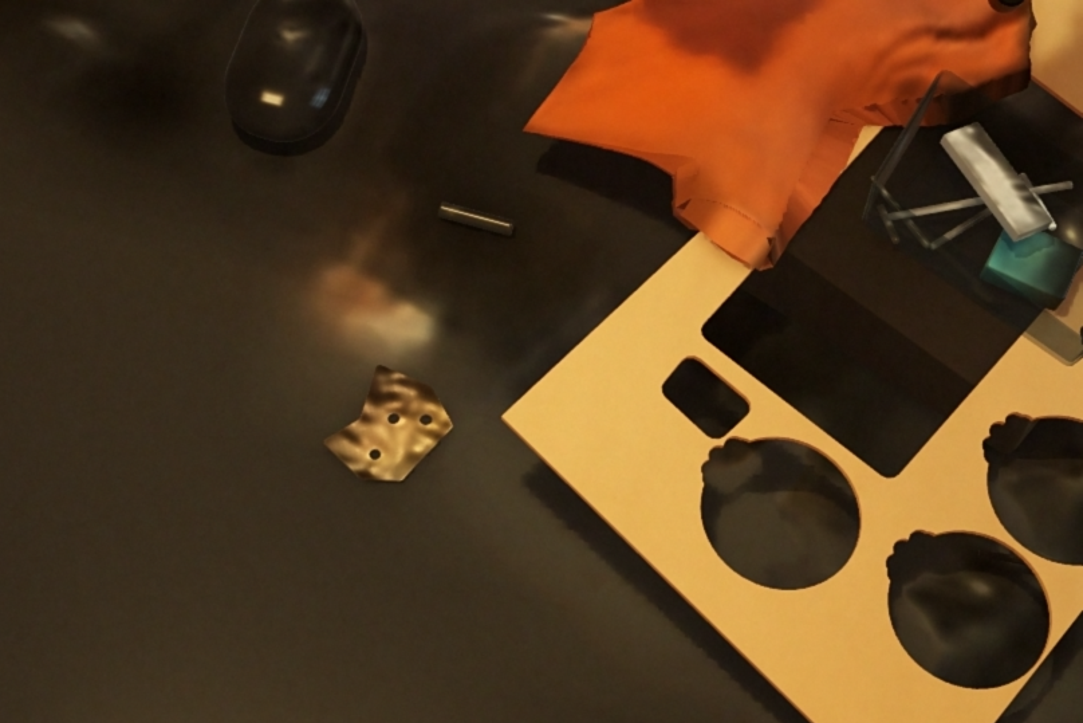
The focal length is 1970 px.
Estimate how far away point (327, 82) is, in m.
1.014
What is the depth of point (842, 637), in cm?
85.1
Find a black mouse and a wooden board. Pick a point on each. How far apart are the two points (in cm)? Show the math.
Black mouse: at (280, 40), depth ≈ 101.8 cm
Wooden board: at (591, 440), depth ≈ 88.0 cm
Gap across the image ≈ 25.0 cm
Depth gap = 101.8 − 88.0 = 13.8 cm
Distance = √(gap across the image² + depth gap²) = √(25.0² + 13.8²) = 28.6 cm
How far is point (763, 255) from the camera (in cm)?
91.6
